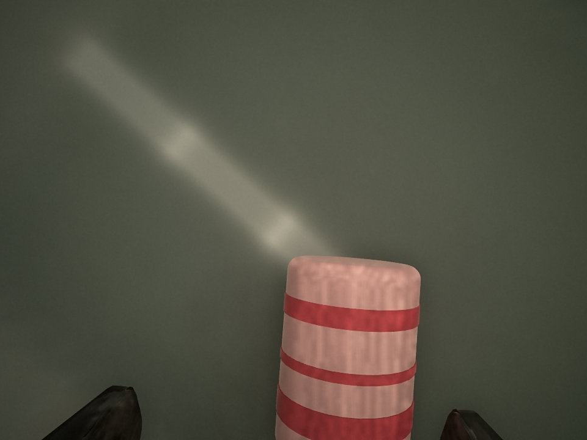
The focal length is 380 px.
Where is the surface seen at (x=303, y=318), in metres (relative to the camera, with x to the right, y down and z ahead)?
(0.002, 0.021, 0.082)

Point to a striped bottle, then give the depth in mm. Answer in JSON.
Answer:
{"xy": [351, 361], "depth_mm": 77}

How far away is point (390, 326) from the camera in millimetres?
79

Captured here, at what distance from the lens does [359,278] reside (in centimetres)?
7.8

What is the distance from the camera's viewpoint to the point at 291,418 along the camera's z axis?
0.082 meters

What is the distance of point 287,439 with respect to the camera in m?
0.083

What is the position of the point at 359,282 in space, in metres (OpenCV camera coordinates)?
(0.013, 0.013, 0.078)

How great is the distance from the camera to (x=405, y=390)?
8.2cm

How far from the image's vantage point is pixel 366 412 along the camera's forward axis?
77 millimetres

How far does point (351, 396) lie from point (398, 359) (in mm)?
12

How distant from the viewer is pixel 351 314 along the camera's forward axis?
7.8cm

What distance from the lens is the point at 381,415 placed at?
78mm
